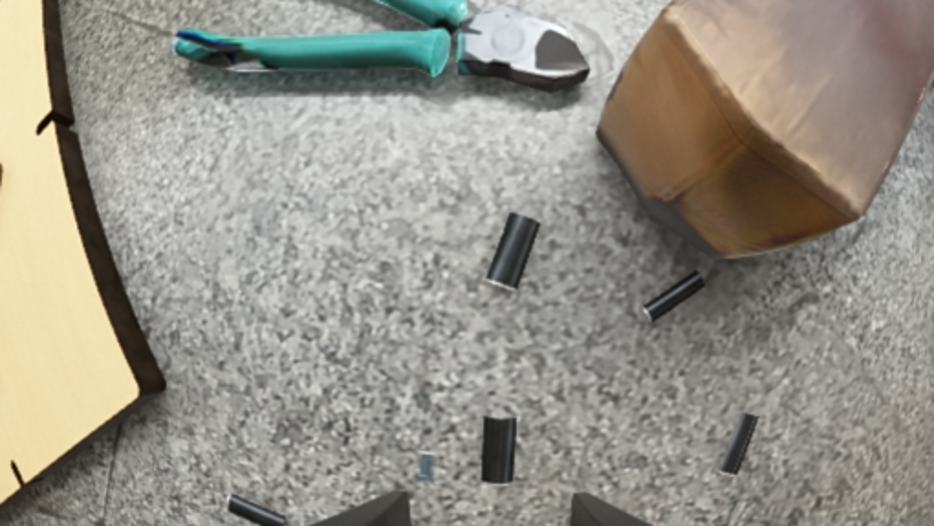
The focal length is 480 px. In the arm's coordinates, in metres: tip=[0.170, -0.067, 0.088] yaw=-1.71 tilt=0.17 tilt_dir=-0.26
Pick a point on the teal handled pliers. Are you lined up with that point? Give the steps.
Teal handled pliers: pixel (559, 61)
Where the gripper would land: (490, 423)
Error right in the picture ≈ 0.024 m
Error up in the picture ≈ 0.119 m
Picture right, in the arm's axes = (cos(yaw), sin(yaw)) = (cos(-1.71), sin(-1.71)) = (-0.139, -0.990)
Picture up, in the arm's axes = (-sin(yaw), cos(yaw)) = (0.990, -0.139)
Move = error right * picture right + error up * picture up = 0.024 * (-0.139, -0.990) + 0.119 * (0.990, -0.139) = (0.114, -0.040) m
New position = tip + move = (0.170, -0.067) + (0.114, -0.040) = (0.284, -0.107) m
Length of the move = sqrt(0.114^2 + (-0.040)^2) = 0.121 m
Lined up (within 0.02 m)? 0.121 >= 0.02, so no
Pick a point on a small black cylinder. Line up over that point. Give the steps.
Small black cylinder: pixel (235, 508)
Where the gripper would land: (490, 423)
Error right in the picture ≈ -0.095 m
Error up in the picture ≈ -0.044 m
Picture right, in the arm's axes = (cos(yaw), sin(yaw)) = (cos(-1.71), sin(-1.71)) = (-0.139, -0.990)
Picture up, in the arm's axes = (-sin(yaw), cos(yaw)) = (0.990, -0.139)
Move = error right * picture right + error up * picture up = -0.095 * (-0.139, -0.990) + (-0.044) * (0.990, -0.139) = (-0.030, 0.100) m
New position = tip + move = (0.170, -0.067) + (-0.030, 0.100) = (0.140, 0.033) m
Length of the move = sqrt((-0.030)^2 + 0.100^2) = 0.104 m
Lined up before moving (within 0.02 m)? 0.104 >= 0.02, so no
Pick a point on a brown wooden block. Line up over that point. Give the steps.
Brown wooden block: pixel (804, 13)
Where the gripper would land: (490, 423)
Error right in the picture ≈ 0.076 m
Error up in the picture ≈ 0.106 m
Picture right, in the arm's axes = (cos(yaw), sin(yaw)) = (cos(-1.71), sin(-1.71)) = (-0.139, -0.990)
Picture up, in the arm's axes = (-sin(yaw), cos(yaw)) = (0.990, -0.139)
Move = error right * picture right + error up * picture up = 0.076 * (-0.139, -0.990) + 0.106 * (0.990, -0.139) = (0.094, -0.090) m
New position = tip + move = (0.170, -0.067) + (0.094, -0.090) = (0.264, -0.157) m
Length of the move = sqrt(0.094^2 + (-0.090)^2) = 0.130 m
Lined up before moving (within 0.02 m)? 0.130 >= 0.02, so no
